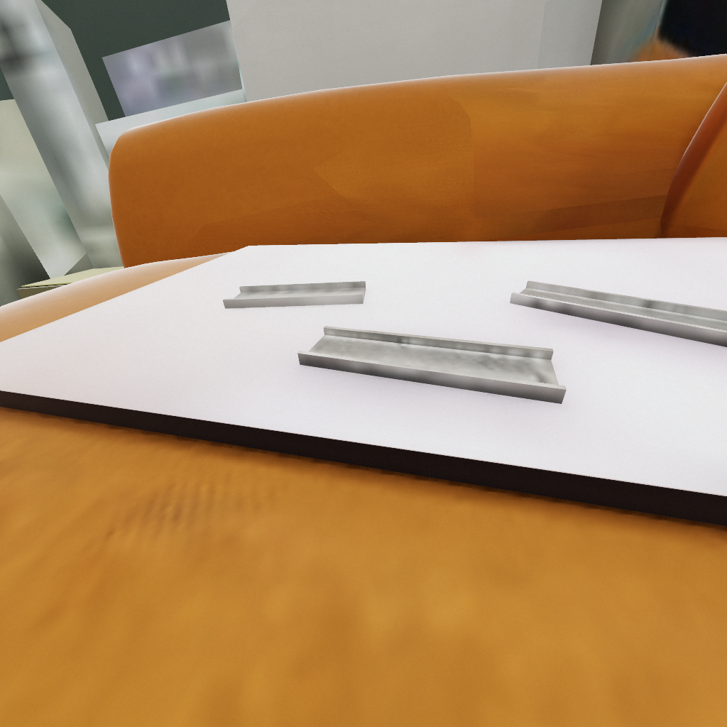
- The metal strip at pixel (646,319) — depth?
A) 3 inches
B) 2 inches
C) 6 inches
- A
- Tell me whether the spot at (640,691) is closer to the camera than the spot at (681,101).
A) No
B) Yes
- B
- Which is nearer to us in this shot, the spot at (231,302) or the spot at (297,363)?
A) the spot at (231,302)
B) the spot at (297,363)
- B
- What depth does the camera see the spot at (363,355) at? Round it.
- 3 inches
